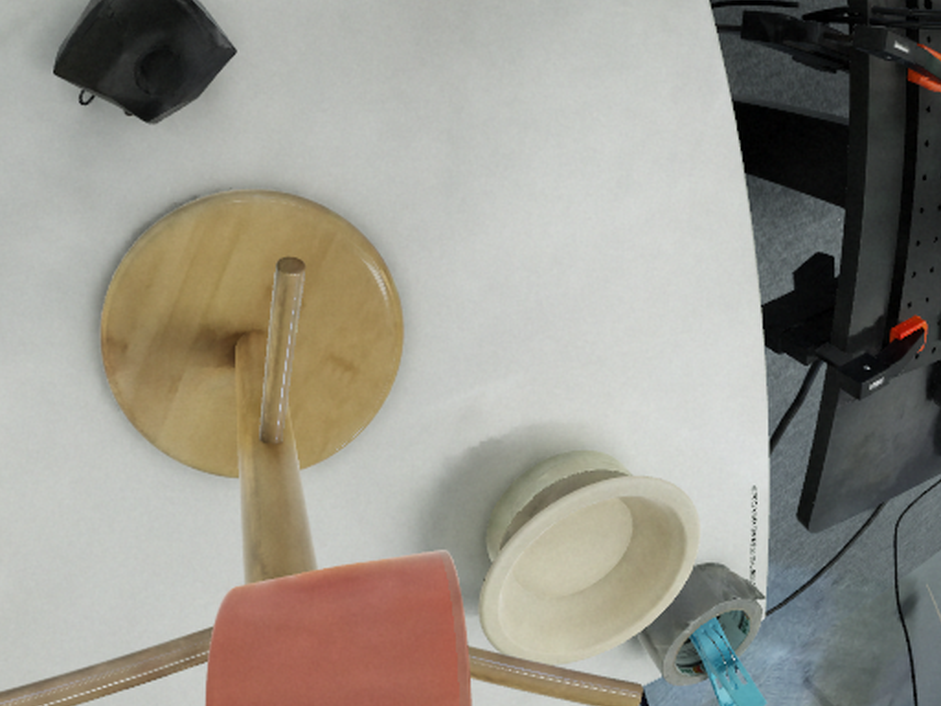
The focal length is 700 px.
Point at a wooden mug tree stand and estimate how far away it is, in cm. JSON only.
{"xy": [283, 298], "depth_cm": 20.3}
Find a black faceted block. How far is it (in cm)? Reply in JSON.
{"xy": [149, 26], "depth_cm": 25.4}
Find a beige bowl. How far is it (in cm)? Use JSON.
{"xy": [618, 545], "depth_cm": 46.4}
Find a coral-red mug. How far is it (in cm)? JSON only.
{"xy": [351, 671], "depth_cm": 9.8}
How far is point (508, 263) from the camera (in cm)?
38.7
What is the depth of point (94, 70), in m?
0.257
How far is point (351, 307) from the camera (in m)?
0.366
